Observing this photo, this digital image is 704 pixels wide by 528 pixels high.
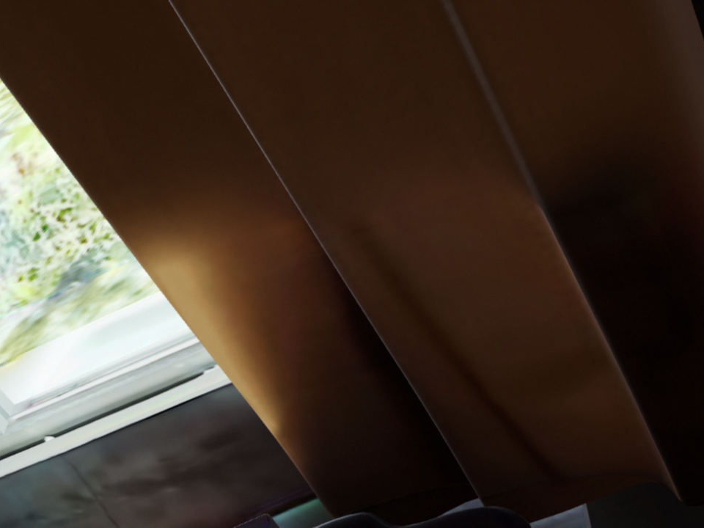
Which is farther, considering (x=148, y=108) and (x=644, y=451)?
(x=644, y=451)

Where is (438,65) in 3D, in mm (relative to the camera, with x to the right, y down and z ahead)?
(66, -151, 725)

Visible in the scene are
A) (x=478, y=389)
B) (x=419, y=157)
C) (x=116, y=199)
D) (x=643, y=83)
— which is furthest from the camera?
(x=478, y=389)

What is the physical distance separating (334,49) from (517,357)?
33.9 centimetres

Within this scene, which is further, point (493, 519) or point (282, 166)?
point (493, 519)

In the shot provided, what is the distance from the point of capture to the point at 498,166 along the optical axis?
771 millimetres

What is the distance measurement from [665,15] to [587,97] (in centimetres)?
11.6

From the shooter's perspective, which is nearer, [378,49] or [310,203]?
[378,49]

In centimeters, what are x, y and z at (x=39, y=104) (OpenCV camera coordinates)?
(-25.7, -13.1, 78.4)

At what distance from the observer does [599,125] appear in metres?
0.709

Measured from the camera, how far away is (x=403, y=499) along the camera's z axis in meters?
1.039

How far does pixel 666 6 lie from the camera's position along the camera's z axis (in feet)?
2.488

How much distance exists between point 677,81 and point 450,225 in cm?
21.2

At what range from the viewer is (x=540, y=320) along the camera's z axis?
2.816 feet

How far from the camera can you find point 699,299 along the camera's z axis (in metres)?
0.808

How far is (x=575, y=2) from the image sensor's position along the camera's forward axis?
66.6cm

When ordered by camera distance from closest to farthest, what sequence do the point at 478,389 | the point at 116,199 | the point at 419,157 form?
the point at 419,157, the point at 116,199, the point at 478,389

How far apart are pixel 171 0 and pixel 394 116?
0.189m

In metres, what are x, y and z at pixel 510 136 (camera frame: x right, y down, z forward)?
(0.120, -0.097, 0.724)

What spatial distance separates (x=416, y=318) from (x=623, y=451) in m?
0.269

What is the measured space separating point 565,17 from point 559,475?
1.597 feet

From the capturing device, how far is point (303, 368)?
36.93 inches

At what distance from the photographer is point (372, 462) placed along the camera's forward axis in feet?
3.311
